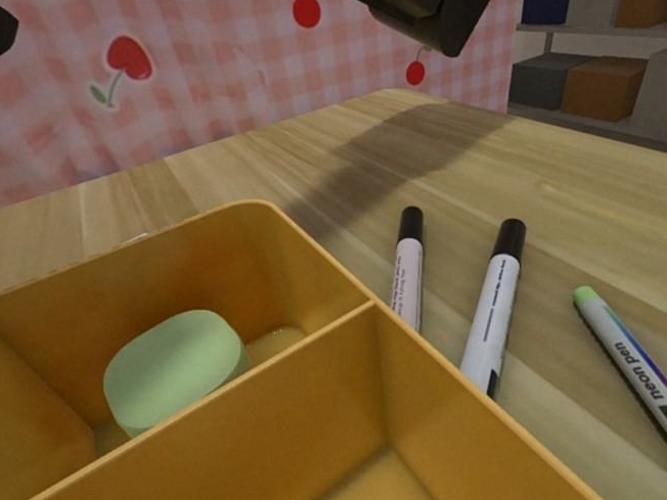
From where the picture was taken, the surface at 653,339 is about 170 mm away.
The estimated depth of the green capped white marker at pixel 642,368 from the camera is 147 mm.
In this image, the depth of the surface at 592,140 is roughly 338 mm.
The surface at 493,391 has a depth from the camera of 151 mm.
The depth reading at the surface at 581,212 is 255 mm.
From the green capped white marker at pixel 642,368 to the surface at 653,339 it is 34 mm.
